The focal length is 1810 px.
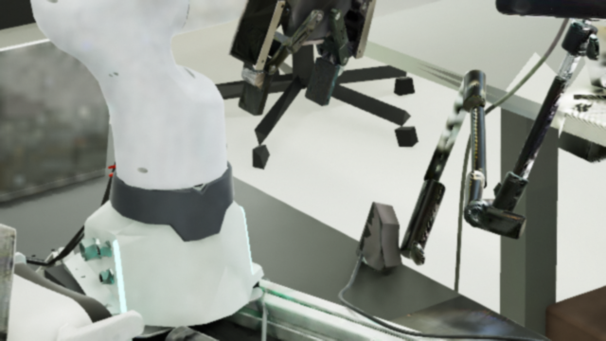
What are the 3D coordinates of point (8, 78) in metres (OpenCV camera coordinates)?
(-0.352, -0.111, 2.170)

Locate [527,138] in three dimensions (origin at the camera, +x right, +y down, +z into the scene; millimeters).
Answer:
(227, -32, 1834)

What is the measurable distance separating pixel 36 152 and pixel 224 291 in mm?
543

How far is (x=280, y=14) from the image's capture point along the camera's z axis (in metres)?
1.425

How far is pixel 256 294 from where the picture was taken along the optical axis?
1.863 metres

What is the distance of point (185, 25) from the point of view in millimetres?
1707

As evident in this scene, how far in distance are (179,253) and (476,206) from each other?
0.311 m

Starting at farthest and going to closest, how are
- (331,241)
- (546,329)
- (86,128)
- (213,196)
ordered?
(546,329) > (86,128) > (331,241) > (213,196)

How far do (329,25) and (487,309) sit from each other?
546 millimetres

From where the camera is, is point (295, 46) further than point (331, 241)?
No

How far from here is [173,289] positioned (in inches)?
69.85

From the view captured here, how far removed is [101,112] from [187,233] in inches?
21.90

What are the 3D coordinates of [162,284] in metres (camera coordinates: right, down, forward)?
(-0.138, 0.112, 1.776)

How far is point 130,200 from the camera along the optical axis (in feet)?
5.774

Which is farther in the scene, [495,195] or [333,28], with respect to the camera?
[495,195]

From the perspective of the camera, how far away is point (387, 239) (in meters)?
2.021

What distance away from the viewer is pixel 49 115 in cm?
223.5

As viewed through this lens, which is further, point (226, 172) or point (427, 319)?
point (427, 319)

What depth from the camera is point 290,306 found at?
1.838 meters

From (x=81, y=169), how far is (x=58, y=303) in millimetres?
716

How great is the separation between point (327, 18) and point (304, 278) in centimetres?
59.5

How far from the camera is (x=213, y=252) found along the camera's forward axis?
5.848ft

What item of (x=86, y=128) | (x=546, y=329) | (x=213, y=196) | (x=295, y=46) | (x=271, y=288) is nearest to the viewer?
(x=295, y=46)
